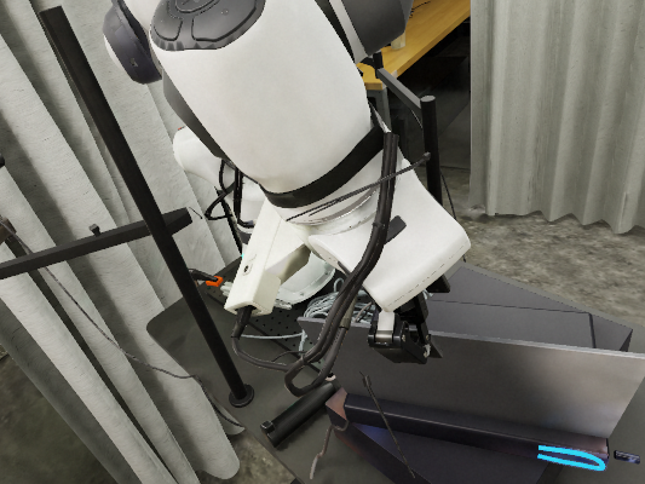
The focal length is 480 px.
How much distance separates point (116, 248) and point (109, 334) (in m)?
0.250

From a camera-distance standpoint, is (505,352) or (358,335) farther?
(358,335)

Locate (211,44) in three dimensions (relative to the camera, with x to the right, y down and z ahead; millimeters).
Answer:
(-49, -86, 206)

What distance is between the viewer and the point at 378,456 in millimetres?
731

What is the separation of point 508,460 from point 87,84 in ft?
2.378

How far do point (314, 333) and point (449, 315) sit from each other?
33.3 centimetres

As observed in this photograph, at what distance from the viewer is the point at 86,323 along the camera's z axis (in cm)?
122.3

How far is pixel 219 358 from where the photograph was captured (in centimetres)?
84.7

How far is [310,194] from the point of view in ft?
0.875

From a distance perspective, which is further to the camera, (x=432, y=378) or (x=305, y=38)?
(x=432, y=378)

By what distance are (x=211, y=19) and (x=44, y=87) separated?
3.710ft

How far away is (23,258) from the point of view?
0.751 metres

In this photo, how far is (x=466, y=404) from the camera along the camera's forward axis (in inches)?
25.15

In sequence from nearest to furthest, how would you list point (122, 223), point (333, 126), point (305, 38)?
point (305, 38) → point (333, 126) → point (122, 223)

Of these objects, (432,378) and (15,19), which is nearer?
(432,378)

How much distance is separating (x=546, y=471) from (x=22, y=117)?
1.165 meters

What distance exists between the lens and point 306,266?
3.413ft

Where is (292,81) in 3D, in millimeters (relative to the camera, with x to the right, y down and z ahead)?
(-14, -74, 220)

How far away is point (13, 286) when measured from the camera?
3.369 ft

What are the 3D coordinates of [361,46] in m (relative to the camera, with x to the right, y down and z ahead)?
(0.025, -0.129, 0.318)

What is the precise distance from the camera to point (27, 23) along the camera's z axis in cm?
99.6

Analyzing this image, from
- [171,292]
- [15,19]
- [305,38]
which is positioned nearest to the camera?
[305,38]

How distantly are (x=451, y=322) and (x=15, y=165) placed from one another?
109.4 cm
